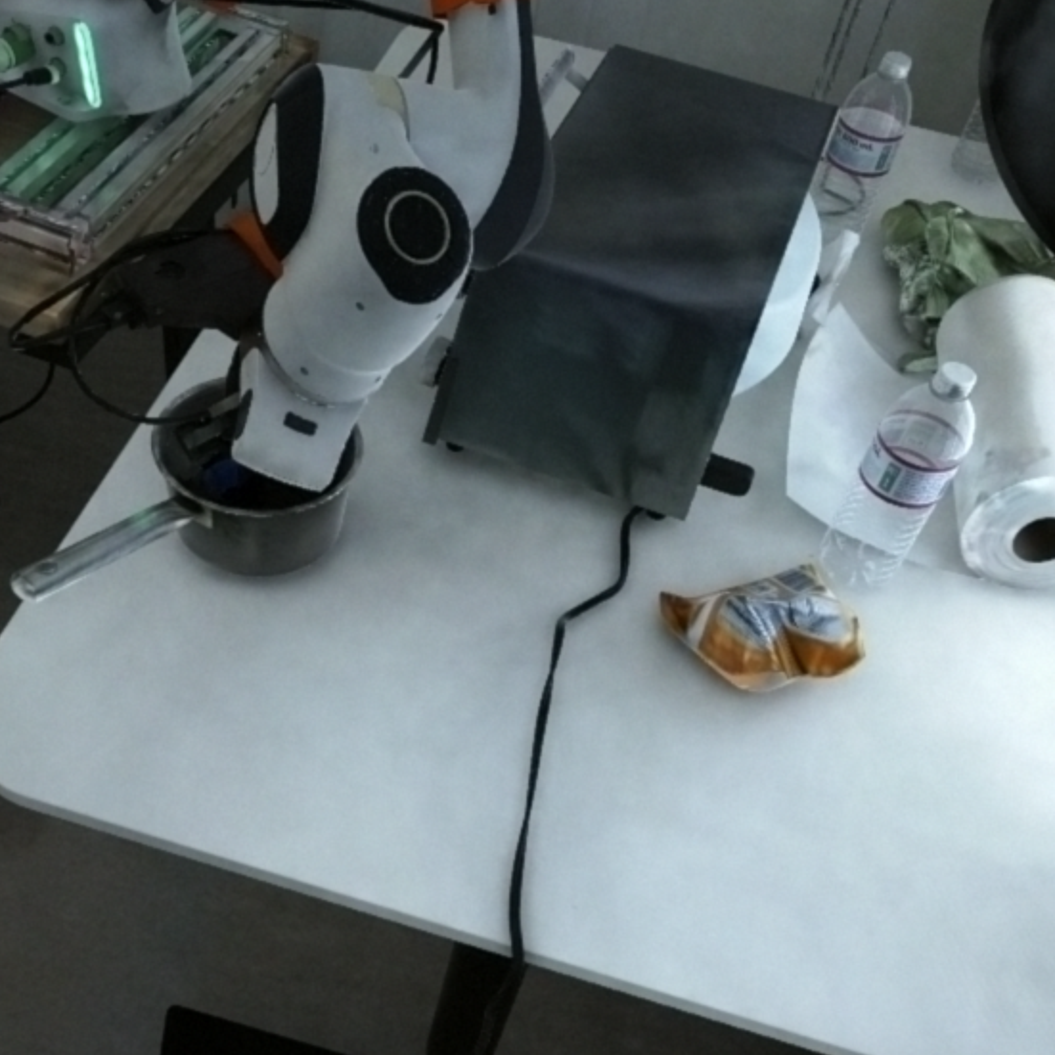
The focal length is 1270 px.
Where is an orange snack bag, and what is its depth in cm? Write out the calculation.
Location: (770, 621)
Edge pixels: (689, 646), (855, 613)
Apparent span = sqrt((855 - 689)^2 + (646 - 613)^2) = 169 px
Physical span: about 12.3 cm
Distance = focal length * physical span / apparent span = 1270 * 12.3 / 169 = 92.4 cm
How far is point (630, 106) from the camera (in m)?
1.04
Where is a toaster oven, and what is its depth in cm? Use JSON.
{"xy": [563, 330], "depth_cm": 92.7}
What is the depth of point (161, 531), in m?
0.87
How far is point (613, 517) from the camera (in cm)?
104.6
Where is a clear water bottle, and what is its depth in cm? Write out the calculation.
Location: (937, 426)
Edge pixels: (859, 466), (935, 504)
Apparent span = sqrt((935 - 859)^2 + (504 - 466)^2) = 85 px
Physical span: about 6.2 cm
Distance = focal length * physical span / apparent span = 1270 * 6.2 / 85 = 92.6 cm
